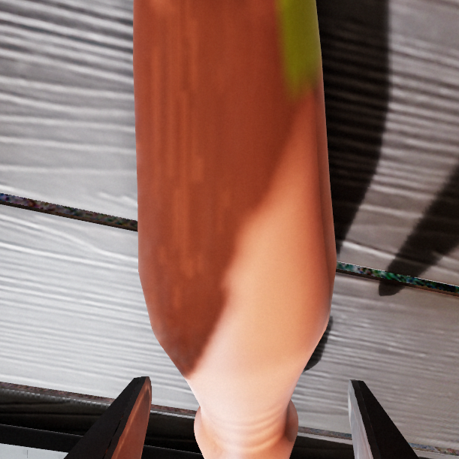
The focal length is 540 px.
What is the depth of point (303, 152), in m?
0.064
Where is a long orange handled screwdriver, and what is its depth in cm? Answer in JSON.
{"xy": [262, 113], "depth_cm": 5.8}
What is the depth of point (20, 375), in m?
0.130
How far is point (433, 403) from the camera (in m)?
0.137
